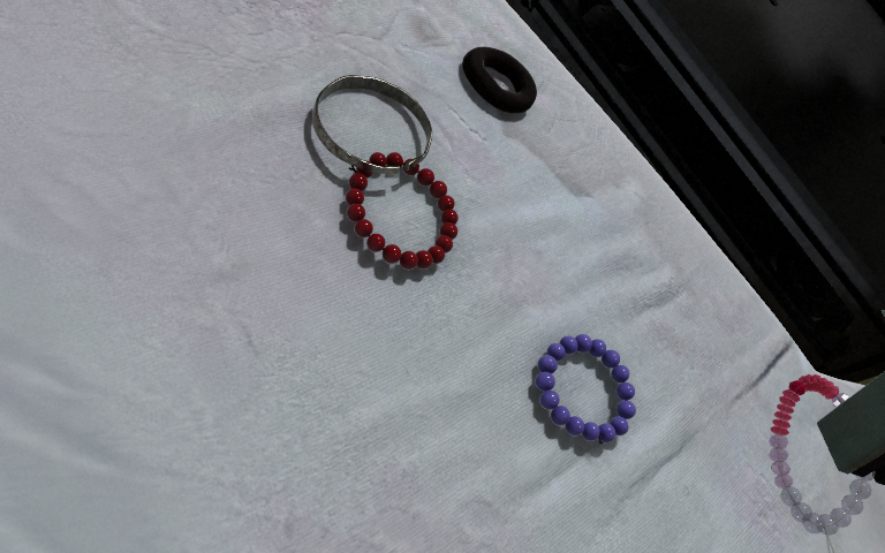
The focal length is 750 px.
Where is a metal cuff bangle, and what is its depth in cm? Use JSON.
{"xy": [394, 169], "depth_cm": 36.7}
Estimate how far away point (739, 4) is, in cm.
76.4
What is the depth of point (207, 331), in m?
0.303
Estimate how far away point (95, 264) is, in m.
0.293
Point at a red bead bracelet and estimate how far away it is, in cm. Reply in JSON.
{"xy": [447, 205], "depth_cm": 37.9}
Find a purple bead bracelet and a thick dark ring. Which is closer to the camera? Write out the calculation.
Purple bead bracelet: at (610, 430), depth ≈ 36.6 cm
Thick dark ring: at (496, 59), depth ≈ 44.9 cm
Comparison: 36.6 < 44.9
Closer to the camera: purple bead bracelet
